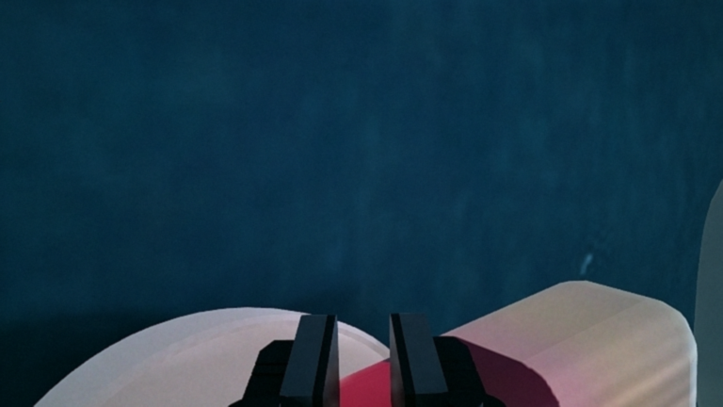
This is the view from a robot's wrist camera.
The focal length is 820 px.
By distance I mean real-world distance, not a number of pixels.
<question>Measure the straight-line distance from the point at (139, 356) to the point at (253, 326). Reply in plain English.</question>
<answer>Around 0.024 m, point to point.</answer>
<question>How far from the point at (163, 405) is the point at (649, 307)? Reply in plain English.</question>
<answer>Around 0.123 m.</answer>
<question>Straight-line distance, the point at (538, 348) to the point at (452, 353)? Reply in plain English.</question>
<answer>It's about 0.041 m.</answer>
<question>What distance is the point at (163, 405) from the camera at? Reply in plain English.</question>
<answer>I'd estimate 0.206 m.</answer>
